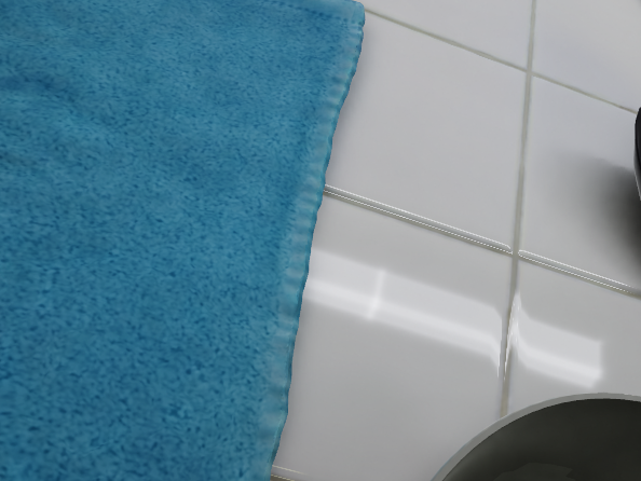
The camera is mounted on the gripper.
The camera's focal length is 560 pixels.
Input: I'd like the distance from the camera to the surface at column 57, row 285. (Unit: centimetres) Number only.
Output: 18.4
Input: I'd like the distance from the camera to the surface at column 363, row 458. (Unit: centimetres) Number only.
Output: 18.6
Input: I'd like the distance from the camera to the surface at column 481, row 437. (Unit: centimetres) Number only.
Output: 13.0
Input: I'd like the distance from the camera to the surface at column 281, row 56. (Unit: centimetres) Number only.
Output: 24.6
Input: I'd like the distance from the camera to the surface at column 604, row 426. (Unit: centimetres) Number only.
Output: 15.4
